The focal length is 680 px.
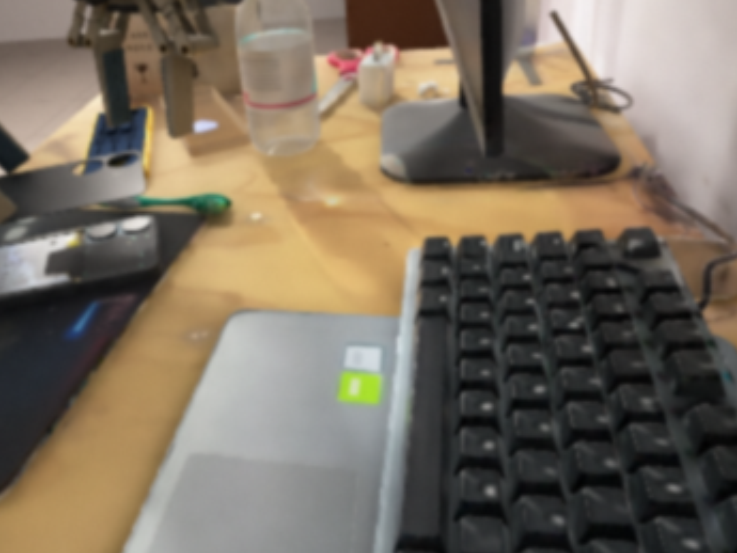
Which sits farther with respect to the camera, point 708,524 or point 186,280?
point 186,280

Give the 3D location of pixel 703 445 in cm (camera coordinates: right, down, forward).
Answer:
(11.2, 5.6, 26.3)

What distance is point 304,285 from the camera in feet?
1.408

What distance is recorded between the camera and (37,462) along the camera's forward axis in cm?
31.4

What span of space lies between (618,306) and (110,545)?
0.242 meters

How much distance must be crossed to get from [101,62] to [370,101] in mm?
299

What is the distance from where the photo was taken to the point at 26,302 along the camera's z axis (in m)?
0.410

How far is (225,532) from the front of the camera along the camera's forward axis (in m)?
0.265

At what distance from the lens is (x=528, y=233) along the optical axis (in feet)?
1.544

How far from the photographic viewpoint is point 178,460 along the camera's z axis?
293 millimetres

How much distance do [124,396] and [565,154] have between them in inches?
14.46

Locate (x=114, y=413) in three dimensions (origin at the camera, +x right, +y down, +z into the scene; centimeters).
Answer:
(-13.4, 7.0, 34.0)

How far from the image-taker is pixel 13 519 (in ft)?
0.946

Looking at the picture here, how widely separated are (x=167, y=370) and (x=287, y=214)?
177mm

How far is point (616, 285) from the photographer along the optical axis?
33.6 centimetres
